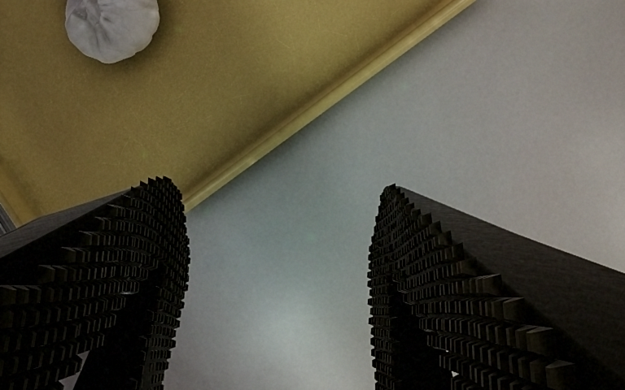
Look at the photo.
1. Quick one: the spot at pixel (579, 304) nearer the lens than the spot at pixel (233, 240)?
Yes
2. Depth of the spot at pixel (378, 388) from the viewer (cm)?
6.7 centimetres
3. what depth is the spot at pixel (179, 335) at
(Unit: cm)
24.4 centimetres
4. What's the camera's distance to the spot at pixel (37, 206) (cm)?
24.9 centimetres
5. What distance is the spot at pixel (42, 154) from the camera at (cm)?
24.4 centimetres
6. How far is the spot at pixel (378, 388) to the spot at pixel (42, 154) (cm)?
23.6 centimetres
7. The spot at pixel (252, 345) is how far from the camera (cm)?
23.4 centimetres
